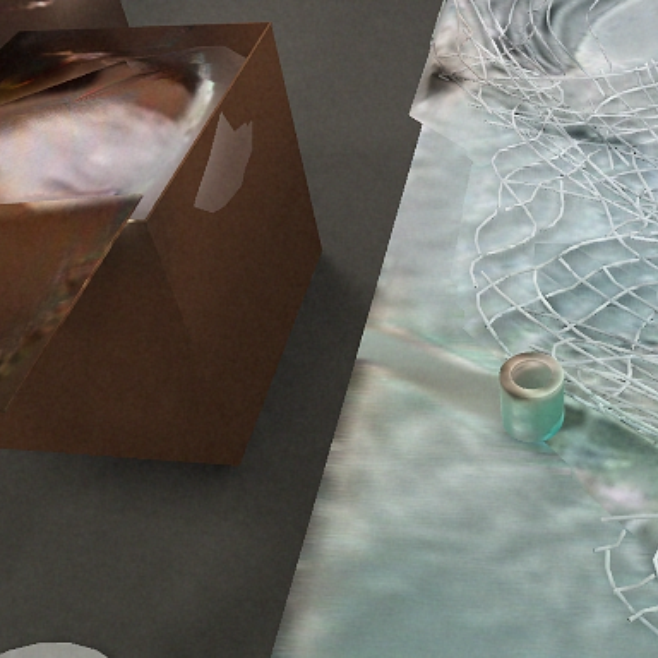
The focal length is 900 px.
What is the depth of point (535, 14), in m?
1.26
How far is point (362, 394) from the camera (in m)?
0.81
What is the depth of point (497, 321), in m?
0.85
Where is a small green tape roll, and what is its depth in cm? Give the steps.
Location: (535, 393)
Endpoints: (531, 351), (531, 441)
Apparent span = 441 - 351 = 90 px
Actual span ≈ 7.4 cm
Depth = focal length · actual span / apparent span = 900 · 7.4 / 90 = 74.0 cm
